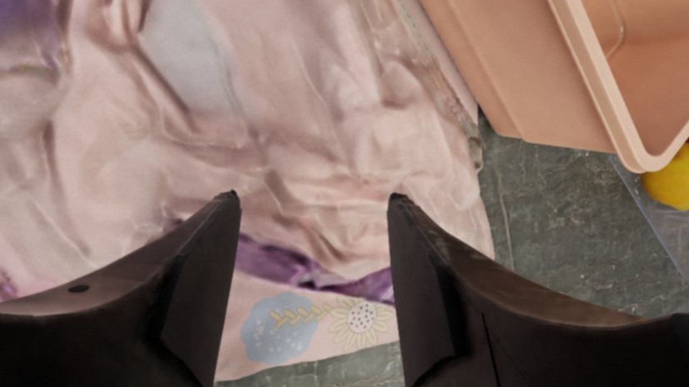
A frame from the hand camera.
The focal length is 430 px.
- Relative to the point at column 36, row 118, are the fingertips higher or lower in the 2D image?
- lower
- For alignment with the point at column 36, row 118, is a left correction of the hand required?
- yes
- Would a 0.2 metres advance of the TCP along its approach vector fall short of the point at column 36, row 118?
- no
